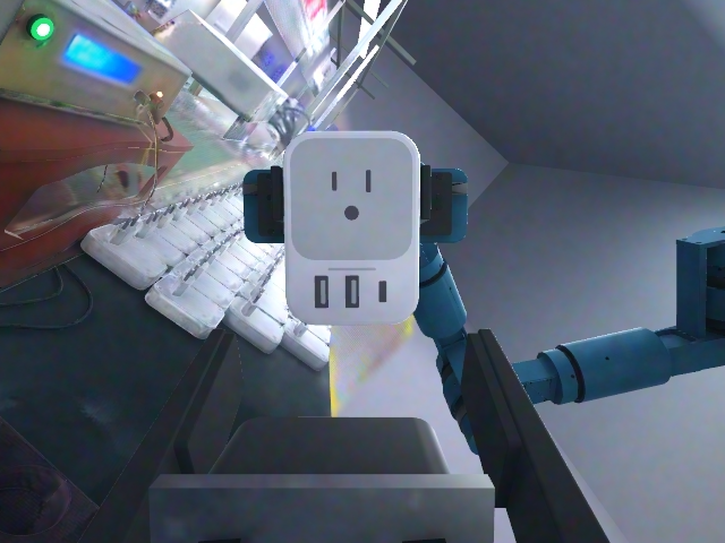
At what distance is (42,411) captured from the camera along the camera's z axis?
0.31 metres

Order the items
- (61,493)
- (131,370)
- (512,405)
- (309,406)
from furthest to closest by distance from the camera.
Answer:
(309,406)
(131,370)
(61,493)
(512,405)

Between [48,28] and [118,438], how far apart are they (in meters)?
0.32

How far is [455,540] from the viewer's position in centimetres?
3.4

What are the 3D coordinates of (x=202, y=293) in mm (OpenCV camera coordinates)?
(-204, 28, 551)

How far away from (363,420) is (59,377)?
379 millimetres

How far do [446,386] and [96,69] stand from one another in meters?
0.55

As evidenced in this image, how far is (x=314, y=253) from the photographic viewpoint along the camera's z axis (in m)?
0.19

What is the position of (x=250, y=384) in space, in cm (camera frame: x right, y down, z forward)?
(-13.0, 13.1, 50.5)

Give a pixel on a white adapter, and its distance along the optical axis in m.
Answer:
(378, 201), 0.187 m

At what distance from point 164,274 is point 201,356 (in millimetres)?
485

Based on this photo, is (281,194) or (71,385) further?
(71,385)

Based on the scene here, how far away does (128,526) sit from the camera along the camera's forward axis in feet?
0.25

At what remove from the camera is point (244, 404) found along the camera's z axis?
467mm

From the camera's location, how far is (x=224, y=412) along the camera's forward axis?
118 mm

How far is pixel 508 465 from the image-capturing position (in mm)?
96

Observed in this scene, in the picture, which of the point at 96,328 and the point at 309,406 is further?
the point at 309,406

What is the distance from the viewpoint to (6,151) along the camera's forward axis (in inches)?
12.13
